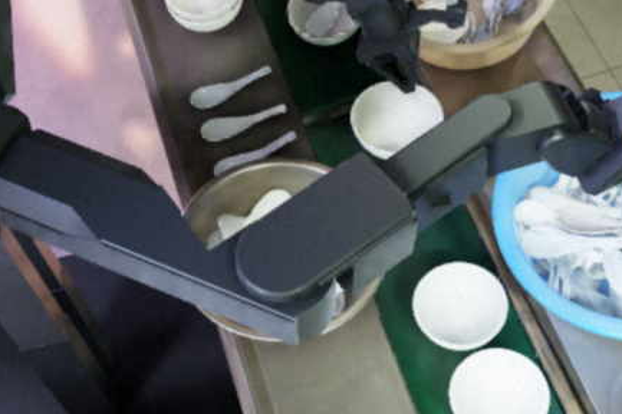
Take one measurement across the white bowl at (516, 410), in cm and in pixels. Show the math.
True size ≈ 11.6 cm
Edges: (449, 392), (548, 392)
Size in pixels = 548 − 449 = 99 px
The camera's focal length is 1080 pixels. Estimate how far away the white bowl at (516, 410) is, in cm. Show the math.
Depth = focal length × true size ÷ size in pixels = 1080 × 11.6 ÷ 99 = 126.5 cm
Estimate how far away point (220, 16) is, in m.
1.586
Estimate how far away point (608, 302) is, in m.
1.306
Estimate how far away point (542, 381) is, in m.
1.278
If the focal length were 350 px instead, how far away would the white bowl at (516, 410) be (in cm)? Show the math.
Depth = focal length × true size ÷ size in pixels = 350 × 11.6 ÷ 99 = 41.0 cm
